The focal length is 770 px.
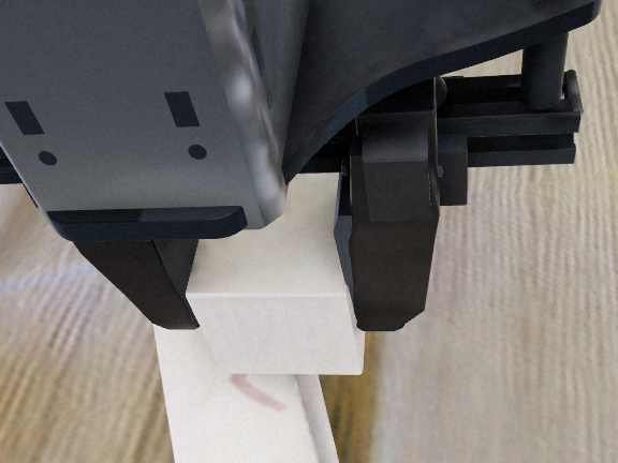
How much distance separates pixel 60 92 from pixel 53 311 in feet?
0.694

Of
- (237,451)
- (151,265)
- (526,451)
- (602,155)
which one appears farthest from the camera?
(602,155)

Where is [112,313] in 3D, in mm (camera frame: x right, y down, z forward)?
(-68, 28, 263)

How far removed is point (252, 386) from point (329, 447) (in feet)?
0.076

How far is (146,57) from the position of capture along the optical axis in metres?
0.066

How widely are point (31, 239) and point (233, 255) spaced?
178mm

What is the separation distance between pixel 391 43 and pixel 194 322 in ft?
0.234

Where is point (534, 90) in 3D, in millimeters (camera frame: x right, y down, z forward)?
(31, -19, 106)

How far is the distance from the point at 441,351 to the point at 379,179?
14.2 cm

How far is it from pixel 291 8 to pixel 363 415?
16.0 centimetres

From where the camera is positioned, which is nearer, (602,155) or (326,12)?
(326,12)

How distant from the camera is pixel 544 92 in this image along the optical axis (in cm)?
10.6

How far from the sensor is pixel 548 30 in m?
0.094

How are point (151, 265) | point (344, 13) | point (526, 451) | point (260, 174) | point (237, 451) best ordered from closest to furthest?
point (260, 174) < point (344, 13) < point (151, 265) < point (237, 451) < point (526, 451)

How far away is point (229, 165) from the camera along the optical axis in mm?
76

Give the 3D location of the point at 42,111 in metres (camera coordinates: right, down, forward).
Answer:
(-0.025, -0.011, 0.073)

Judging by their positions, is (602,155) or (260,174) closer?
(260,174)

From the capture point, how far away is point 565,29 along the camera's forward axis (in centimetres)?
9.5

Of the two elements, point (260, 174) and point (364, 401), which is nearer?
point (260, 174)

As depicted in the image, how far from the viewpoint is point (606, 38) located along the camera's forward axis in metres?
0.323

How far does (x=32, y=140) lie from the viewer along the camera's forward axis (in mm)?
76

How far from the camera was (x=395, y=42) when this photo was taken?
0.310 feet

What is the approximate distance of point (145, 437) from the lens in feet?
0.761
